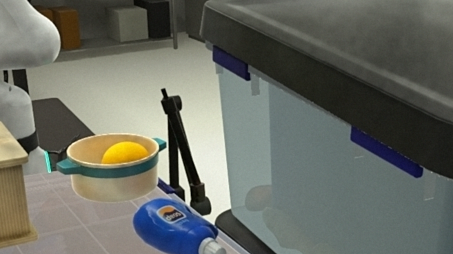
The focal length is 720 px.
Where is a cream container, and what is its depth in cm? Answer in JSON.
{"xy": [118, 182], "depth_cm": 94.8}
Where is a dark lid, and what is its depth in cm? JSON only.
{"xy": [357, 60], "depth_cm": 70.2}
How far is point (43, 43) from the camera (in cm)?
147.1
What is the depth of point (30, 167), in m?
1.570
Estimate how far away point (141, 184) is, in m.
0.967
